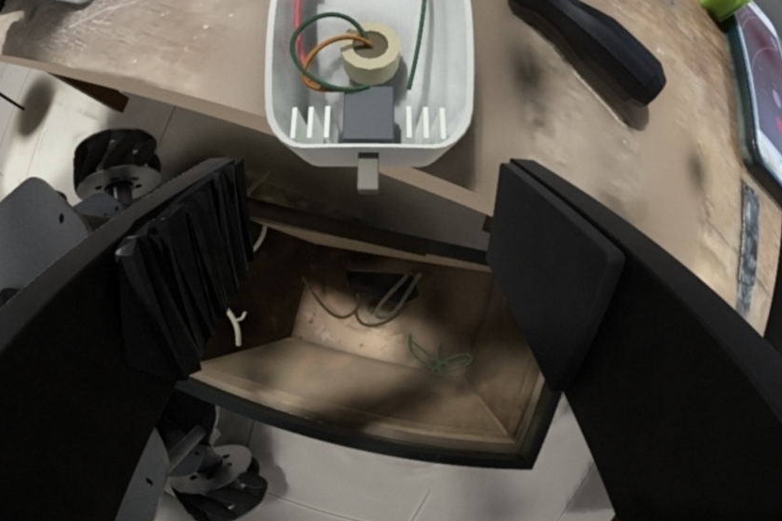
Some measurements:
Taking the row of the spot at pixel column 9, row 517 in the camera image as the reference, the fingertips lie above it.
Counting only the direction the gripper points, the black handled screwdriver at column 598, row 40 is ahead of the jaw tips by 2.8 cm.
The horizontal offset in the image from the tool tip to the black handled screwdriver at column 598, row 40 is 7.6 cm to the right.
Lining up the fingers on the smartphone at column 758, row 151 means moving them 19.5 cm to the right and 2.8 cm up.
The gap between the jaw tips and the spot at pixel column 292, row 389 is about 33.6 cm.
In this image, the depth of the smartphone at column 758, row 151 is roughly 9.3 cm.
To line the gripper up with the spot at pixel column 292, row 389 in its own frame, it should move 9.4 cm to the left and 28.0 cm down.
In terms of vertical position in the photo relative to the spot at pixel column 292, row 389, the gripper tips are further up.
